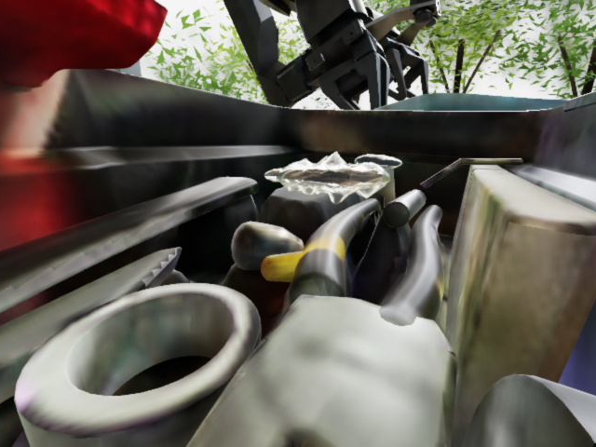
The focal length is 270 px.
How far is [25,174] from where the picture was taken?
6.5cm

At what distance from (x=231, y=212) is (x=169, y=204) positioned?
2.7 cm

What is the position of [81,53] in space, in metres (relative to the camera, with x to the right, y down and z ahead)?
(-0.049, -0.038, 0.064)

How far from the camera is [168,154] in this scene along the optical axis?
0.103 meters

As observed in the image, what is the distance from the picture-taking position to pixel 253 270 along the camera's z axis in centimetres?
7.9

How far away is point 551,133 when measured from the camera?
102 mm

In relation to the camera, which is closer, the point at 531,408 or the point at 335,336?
the point at 531,408

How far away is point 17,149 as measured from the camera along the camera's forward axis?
0.067 m

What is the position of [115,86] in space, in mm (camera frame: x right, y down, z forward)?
(-56, -42, 87)

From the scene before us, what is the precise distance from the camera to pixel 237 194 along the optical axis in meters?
0.103

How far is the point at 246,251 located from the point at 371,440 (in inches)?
2.09

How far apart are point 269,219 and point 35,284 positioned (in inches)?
2.64

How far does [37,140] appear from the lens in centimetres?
7.0

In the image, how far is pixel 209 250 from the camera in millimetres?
101

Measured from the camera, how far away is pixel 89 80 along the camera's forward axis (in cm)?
8.1

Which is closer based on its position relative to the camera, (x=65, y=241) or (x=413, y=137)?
(x=65, y=241)

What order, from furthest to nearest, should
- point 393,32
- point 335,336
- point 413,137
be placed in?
point 393,32 > point 413,137 > point 335,336

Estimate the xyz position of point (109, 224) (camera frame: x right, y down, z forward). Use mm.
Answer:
(-43, 0, 65)

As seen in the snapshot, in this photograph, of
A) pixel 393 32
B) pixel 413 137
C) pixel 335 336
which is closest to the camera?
pixel 335 336

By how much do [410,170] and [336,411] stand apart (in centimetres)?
14.3

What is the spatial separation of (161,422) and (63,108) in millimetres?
82

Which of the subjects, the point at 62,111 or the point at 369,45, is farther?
the point at 369,45

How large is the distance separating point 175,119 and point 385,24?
0.290 metres
